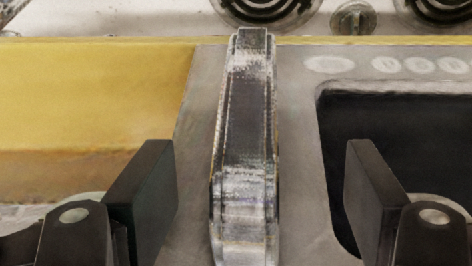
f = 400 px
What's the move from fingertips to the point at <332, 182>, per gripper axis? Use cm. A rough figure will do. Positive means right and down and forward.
[3, 2, 3]
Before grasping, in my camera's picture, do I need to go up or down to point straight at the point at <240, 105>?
up
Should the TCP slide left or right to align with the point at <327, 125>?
right
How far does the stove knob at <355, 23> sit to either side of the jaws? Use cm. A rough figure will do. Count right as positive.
10
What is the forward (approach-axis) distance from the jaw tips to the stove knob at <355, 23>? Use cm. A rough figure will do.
35
